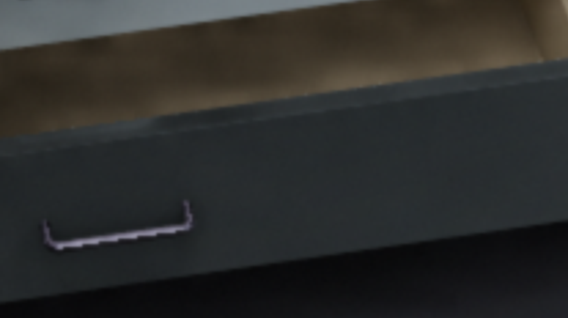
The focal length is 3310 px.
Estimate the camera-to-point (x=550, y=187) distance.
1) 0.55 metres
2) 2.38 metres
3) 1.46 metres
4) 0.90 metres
2
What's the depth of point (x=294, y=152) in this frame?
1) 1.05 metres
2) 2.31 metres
2
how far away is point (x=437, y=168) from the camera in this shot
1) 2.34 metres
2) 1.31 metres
1
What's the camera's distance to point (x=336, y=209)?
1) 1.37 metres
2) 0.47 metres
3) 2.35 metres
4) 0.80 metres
3
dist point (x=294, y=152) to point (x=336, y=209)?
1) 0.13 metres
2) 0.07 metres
2
